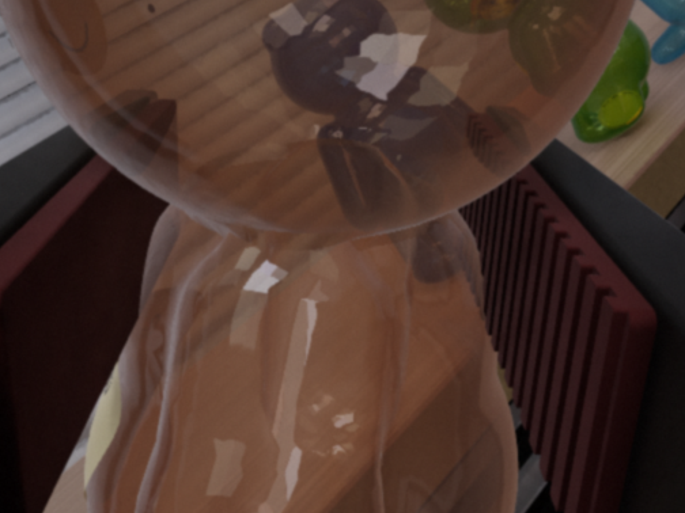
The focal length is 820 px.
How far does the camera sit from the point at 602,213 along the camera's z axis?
0.075 m

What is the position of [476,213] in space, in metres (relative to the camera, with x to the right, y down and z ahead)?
(0.018, -0.006, 0.111)

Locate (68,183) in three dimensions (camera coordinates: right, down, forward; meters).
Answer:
(-0.026, -0.007, 0.080)

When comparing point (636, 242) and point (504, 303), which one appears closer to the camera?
point (636, 242)

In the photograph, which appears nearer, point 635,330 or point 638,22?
point 635,330

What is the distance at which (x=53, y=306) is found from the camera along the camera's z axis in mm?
68

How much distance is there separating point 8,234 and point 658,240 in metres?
0.054

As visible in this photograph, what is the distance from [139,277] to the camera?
100 millimetres

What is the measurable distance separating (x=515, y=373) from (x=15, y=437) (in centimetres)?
4.9

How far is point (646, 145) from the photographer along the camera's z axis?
0.425 meters

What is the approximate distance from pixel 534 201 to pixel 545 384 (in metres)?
0.019

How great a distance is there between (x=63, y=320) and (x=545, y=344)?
0.141 feet

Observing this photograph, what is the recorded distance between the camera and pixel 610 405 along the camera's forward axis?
61mm

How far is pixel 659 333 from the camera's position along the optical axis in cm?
5.7

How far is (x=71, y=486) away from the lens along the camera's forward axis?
1.820 ft

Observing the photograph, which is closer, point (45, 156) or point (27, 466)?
point (27, 466)

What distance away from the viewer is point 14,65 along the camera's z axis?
26.49 inches

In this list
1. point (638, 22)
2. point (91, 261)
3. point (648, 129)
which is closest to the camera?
point (91, 261)

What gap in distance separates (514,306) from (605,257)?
21 mm

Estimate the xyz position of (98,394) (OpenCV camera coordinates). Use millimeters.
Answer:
(-25, 14, 83)

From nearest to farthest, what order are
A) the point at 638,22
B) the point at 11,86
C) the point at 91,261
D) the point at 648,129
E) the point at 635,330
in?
the point at 635,330
the point at 91,261
the point at 648,129
the point at 11,86
the point at 638,22

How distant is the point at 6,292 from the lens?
57 millimetres

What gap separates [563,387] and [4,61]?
0.687 meters
